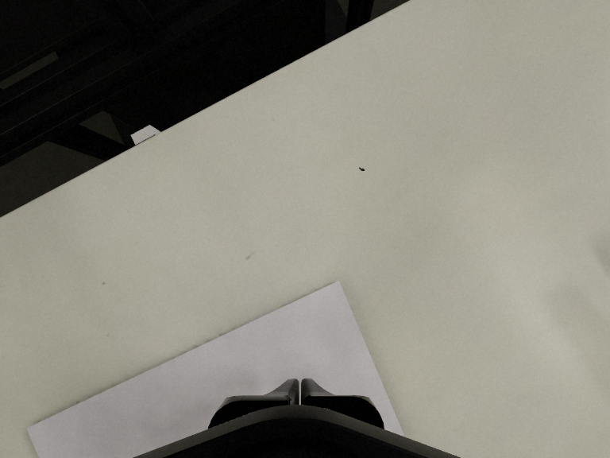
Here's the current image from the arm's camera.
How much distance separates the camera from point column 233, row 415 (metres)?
0.088 metres
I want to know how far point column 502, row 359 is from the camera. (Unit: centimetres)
17.3 centimetres
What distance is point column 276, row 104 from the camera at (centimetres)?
18.4 centimetres
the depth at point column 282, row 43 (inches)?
20.8 inches
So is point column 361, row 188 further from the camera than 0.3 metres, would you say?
no
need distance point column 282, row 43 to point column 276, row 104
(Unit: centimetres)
42.5 centimetres
